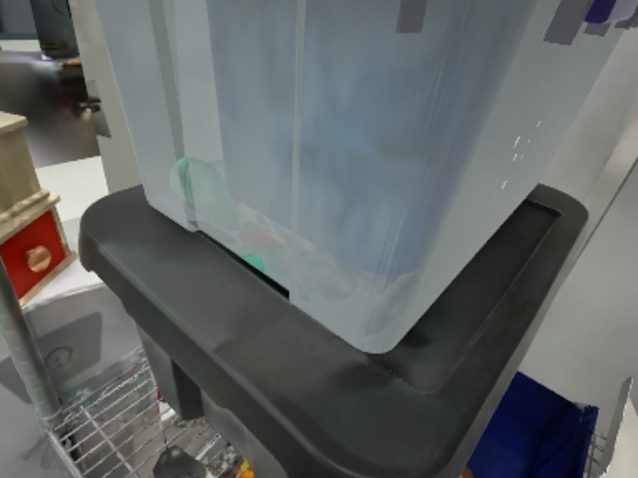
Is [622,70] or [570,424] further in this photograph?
[622,70]

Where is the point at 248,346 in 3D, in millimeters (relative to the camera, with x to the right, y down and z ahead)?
(-54, 81, 293)

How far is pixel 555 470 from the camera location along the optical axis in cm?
44.8

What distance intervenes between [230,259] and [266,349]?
0.111 m

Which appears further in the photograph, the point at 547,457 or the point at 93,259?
the point at 547,457

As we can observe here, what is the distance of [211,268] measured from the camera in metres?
0.359

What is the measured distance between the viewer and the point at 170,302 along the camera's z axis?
31.8 centimetres

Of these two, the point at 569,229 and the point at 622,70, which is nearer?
the point at 569,229

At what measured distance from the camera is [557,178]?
1.028 metres

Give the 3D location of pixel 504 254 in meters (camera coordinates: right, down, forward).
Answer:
(0.208, 0.018, 0.444)

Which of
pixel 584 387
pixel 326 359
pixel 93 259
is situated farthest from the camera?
pixel 584 387

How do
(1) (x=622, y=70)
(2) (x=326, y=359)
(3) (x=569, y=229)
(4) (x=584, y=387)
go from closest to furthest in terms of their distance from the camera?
(2) (x=326, y=359)
(3) (x=569, y=229)
(1) (x=622, y=70)
(4) (x=584, y=387)

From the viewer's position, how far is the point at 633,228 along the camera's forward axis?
3.194 feet

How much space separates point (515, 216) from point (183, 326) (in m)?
0.437

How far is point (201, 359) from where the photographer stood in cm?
29.4

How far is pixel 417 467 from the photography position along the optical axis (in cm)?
23.3

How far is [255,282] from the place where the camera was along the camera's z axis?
0.351 metres

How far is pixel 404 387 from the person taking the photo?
0.276 metres

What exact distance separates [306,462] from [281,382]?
52mm

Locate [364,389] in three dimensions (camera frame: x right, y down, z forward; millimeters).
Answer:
(31, 105, 273)

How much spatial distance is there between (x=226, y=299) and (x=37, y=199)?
423mm

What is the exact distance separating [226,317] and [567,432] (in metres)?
0.456

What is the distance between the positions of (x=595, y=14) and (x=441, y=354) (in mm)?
237
